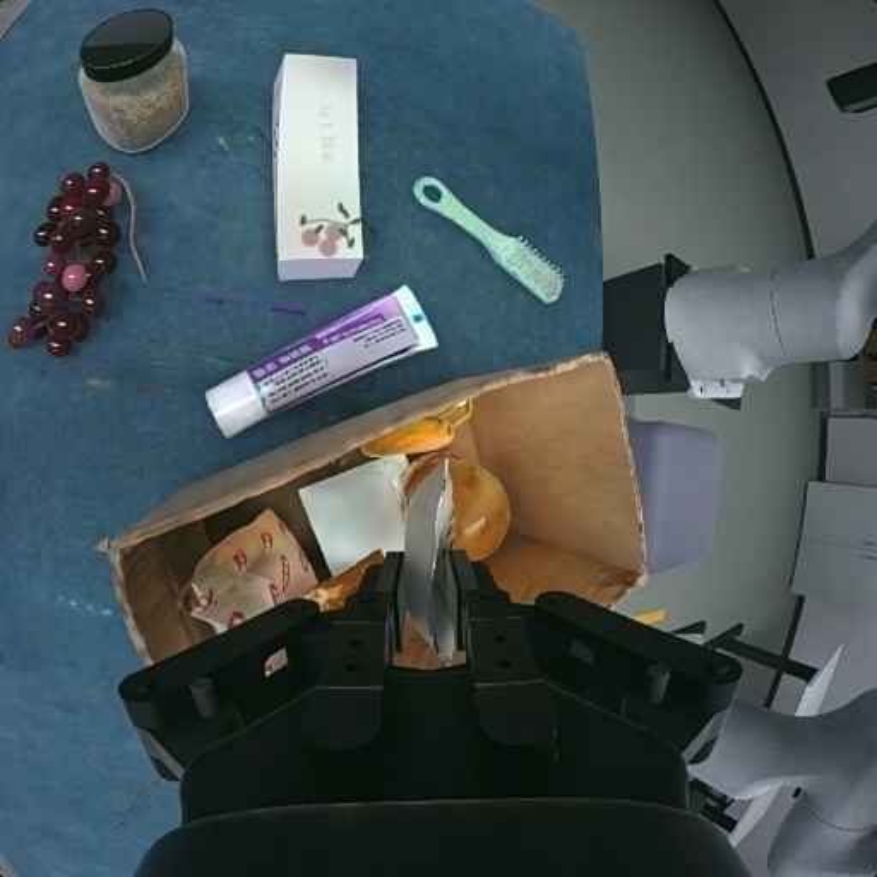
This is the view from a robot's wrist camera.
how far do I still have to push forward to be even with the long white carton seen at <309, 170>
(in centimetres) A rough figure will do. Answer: 12
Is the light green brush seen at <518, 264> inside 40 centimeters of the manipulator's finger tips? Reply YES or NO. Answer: YES
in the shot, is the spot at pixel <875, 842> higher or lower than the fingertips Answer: lower
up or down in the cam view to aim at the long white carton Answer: up
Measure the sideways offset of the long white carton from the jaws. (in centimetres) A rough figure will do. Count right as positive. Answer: -8
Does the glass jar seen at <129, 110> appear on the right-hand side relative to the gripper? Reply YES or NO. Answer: NO
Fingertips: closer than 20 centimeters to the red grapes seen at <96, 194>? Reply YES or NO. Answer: NO
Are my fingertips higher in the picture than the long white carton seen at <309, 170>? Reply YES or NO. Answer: NO
